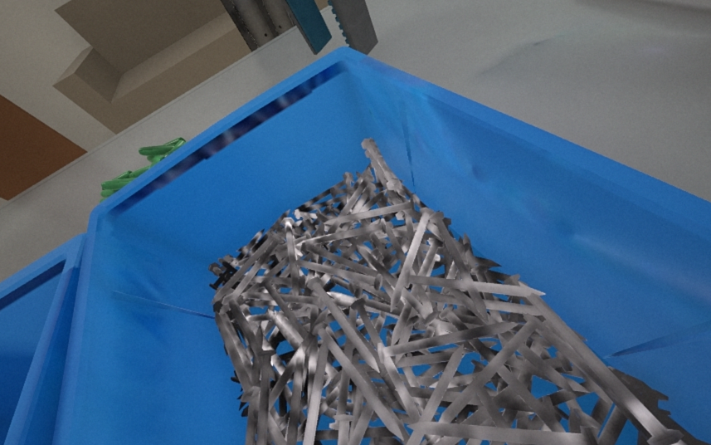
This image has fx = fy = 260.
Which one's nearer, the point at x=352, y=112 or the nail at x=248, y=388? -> nail at x=248, y=388
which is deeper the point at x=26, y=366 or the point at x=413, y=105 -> point at x=26, y=366
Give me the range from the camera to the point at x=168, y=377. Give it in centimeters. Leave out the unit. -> 6.2
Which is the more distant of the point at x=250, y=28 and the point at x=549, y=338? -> point at x=250, y=28
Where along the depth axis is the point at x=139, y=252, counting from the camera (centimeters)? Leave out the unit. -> 8.3
